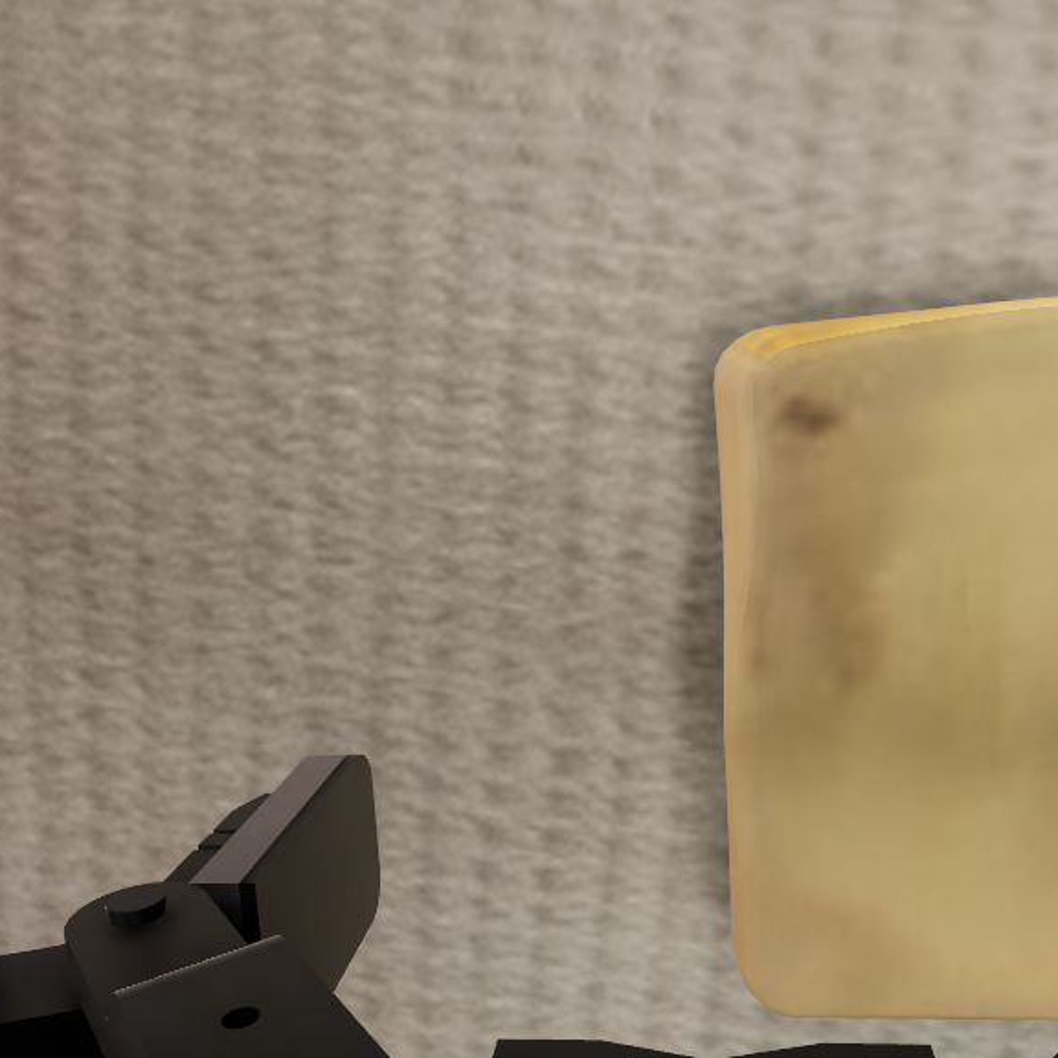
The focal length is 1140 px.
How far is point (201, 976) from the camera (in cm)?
8.1
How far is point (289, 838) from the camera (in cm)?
11.7
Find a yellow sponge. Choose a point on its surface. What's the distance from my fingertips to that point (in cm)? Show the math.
Where the fingertips would meet: at (709, 803), depth ~ 14.7 cm
Yellow sponge: at (888, 544), depth ~ 16.0 cm
Ahead = object depth - fingertip depth = 16.0 - 14.7 = 1.3 cm
Right of the fingertips ~ 2.6 cm
Down from the fingertips ~ -3.3 cm
Distance = sqrt(ahead**2 + right**2 + down**2) = sqrt(1.3**2 + 2.6**2 + (-3.3)**2) = 4.4 cm
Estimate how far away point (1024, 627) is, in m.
0.160
